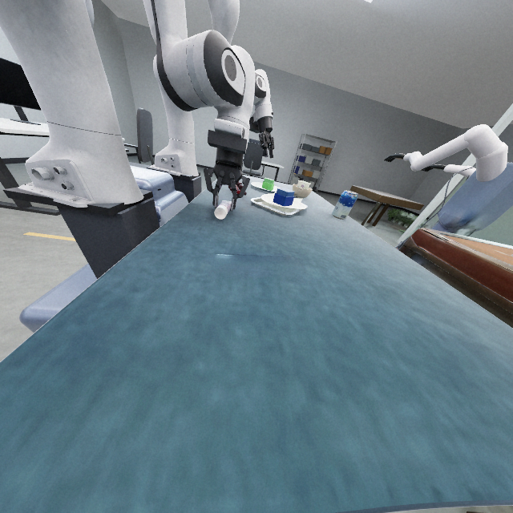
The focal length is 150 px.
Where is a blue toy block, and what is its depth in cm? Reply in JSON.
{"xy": [284, 195], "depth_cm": 63.2}
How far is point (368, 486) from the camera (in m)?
0.110
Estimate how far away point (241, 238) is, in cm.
37.2
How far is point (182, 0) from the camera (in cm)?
29.4
